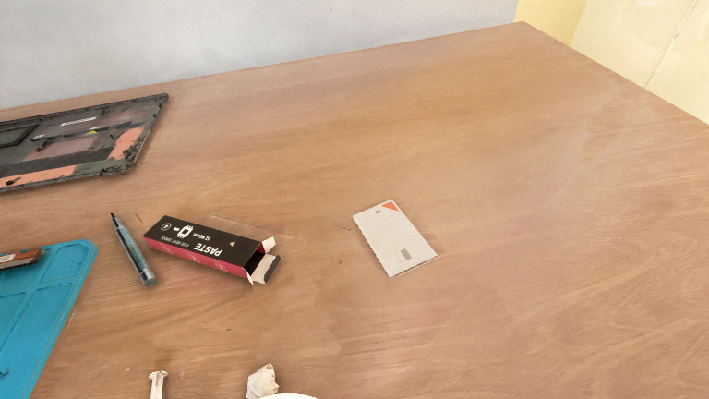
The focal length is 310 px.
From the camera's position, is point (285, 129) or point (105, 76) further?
point (105, 76)

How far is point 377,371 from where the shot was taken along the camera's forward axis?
243mm

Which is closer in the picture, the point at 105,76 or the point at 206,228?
the point at 206,228

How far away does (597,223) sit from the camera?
0.31 metres

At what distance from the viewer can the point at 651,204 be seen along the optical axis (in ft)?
1.06

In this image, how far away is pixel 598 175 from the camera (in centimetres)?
35.8

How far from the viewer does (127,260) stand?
34.3 cm

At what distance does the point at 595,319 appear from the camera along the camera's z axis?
0.25 meters

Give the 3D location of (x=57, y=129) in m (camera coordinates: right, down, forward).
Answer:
(-0.537, -0.126, 0.561)

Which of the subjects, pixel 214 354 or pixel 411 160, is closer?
pixel 214 354

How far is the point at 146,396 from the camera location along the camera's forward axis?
0.812 ft

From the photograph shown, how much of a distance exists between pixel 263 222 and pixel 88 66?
1.894ft

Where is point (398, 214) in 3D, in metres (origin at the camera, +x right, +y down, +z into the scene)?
(0.049, 0.017, 0.346)

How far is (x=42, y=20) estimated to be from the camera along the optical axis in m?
0.56

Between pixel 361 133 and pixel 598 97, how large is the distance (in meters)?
0.36

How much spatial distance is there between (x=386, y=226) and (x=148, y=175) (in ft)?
1.16

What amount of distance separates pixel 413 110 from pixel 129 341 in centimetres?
45.3
